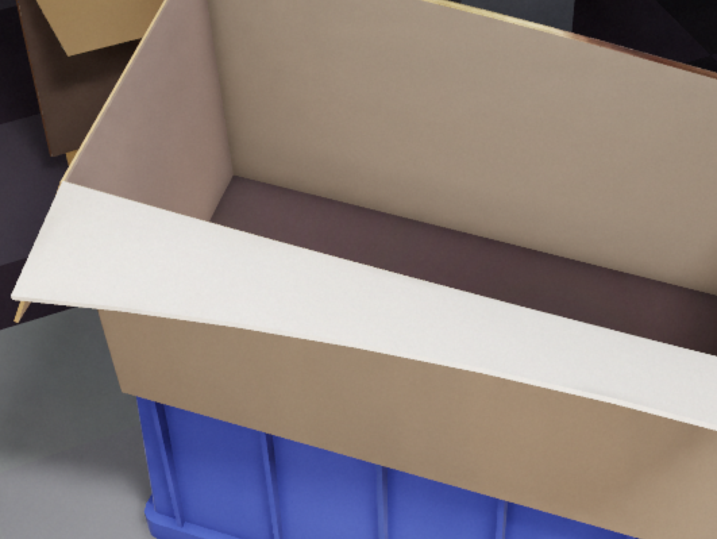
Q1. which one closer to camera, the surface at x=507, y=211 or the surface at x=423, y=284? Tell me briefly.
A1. Going with the surface at x=423, y=284.

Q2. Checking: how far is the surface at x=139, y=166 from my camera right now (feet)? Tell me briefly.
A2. The camera is 4.2 feet from the surface at x=139, y=166.

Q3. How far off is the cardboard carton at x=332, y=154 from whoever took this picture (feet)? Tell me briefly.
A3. 4.9 feet or so.

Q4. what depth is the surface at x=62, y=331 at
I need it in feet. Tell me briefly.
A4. 5.9 feet, roughly.

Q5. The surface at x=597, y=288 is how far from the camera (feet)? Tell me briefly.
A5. Roughly 4.7 feet from the viewpoint.

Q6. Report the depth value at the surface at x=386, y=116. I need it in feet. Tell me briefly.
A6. Approximately 4.6 feet.

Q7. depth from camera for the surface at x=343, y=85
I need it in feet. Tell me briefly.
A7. It's roughly 4.6 feet from the lens.

